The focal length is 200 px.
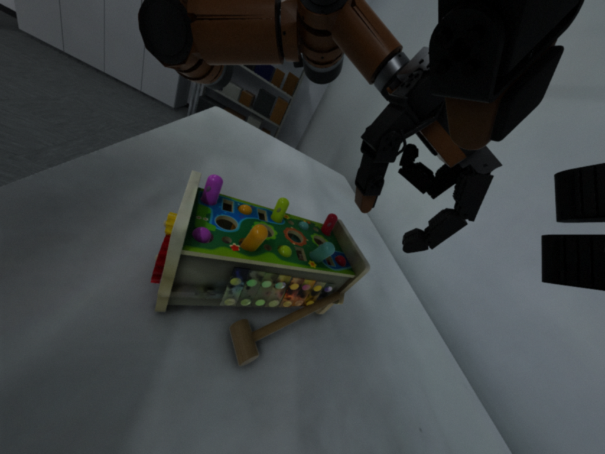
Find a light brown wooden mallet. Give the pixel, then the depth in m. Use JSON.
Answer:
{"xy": [245, 336], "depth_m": 0.239}

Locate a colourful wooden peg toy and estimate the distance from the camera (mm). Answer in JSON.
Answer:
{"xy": [205, 242], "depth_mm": 203}

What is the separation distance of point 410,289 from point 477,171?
0.462 metres

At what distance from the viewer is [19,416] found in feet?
0.476

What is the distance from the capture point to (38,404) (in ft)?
0.499

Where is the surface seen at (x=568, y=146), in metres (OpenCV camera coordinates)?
(0.596, -0.179, 0.448)

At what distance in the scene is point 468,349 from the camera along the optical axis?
18.72 inches

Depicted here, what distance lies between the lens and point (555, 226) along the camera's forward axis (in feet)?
1.383

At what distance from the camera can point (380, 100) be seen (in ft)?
4.406

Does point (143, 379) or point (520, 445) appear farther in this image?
point (520, 445)

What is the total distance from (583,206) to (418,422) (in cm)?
36.5

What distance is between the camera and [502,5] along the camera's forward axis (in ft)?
0.155

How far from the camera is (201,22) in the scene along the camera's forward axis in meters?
0.301

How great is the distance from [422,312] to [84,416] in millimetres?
617

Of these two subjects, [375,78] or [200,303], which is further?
[375,78]

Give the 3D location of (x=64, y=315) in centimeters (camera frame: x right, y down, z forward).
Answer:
(-23.1, 8.6, 19.4)

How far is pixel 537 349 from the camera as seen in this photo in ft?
1.259

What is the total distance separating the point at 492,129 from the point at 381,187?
0.164m

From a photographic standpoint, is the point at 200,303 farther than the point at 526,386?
No
